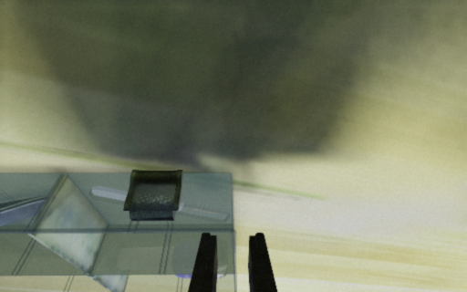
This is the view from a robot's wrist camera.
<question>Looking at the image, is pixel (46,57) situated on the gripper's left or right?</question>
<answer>Left.</answer>
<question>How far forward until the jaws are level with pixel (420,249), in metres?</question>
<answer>About 0.075 m.</answer>
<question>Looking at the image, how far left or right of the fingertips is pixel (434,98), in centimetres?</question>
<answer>8.7 cm right.</answer>
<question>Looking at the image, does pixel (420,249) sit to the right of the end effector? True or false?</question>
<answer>True.</answer>
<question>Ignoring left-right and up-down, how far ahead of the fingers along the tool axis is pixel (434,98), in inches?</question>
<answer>About 0.6 in.</answer>
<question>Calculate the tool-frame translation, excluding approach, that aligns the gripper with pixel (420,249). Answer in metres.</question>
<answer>0.180 m right, 0.088 m down.</answer>
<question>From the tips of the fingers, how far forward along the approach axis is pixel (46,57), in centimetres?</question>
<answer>About 0.9 cm.</answer>
